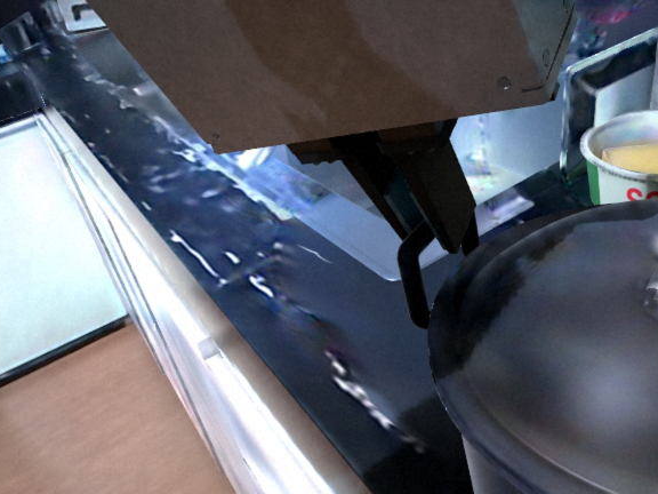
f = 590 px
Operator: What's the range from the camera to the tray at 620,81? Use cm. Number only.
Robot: 49.2
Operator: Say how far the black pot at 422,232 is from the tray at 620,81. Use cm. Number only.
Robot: 33.5
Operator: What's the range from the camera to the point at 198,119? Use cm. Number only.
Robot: 25.2
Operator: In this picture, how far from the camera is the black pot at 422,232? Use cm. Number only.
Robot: 25.8
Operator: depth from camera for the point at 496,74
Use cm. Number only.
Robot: 17.1
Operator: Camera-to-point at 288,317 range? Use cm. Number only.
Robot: 44.9
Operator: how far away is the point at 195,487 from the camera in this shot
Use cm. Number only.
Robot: 130.9
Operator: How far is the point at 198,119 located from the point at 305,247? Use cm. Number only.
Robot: 28.1
